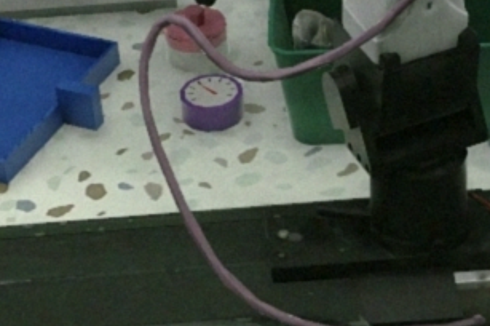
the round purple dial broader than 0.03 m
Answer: Yes.
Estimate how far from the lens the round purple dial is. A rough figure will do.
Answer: Looks like 1.2 m.
